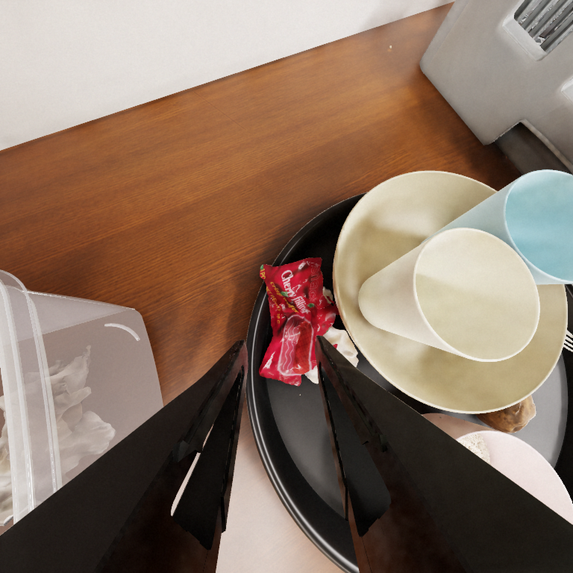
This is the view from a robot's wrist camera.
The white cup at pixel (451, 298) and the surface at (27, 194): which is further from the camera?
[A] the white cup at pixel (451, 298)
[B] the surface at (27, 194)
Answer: B
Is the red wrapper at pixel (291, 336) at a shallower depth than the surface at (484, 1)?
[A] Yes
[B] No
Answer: A
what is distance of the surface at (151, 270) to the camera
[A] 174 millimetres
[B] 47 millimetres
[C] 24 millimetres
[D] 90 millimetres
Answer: A
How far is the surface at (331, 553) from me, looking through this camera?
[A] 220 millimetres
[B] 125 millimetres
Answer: B
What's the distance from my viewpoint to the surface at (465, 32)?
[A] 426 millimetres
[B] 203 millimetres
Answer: B
